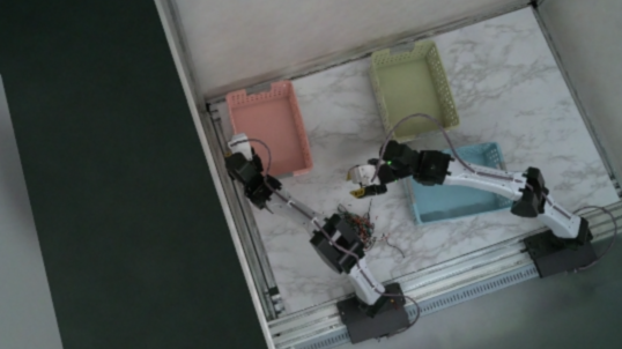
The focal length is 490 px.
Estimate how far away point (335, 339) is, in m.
1.490
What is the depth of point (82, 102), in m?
2.413
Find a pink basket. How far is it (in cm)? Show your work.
Location: (280, 133)
Opposite edges: (257, 85), (281, 178)
Apparent size = √((281 - 257)² + (178 - 85)²) = 96 px
Physical size ≈ 30.3 cm
Distance = focal length × physical size / apparent size = 490 × 30.3 / 96 = 154.7 cm
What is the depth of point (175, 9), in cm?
106.2
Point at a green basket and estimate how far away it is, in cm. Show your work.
Location: (402, 98)
Opposite edges: (377, 101), (448, 81)
Apparent size = √((448 - 377)² + (101 - 81)²) = 74 px
Physical size ≈ 22.2 cm
Distance = focal length × physical size / apparent size = 490 × 22.2 / 74 = 147.0 cm
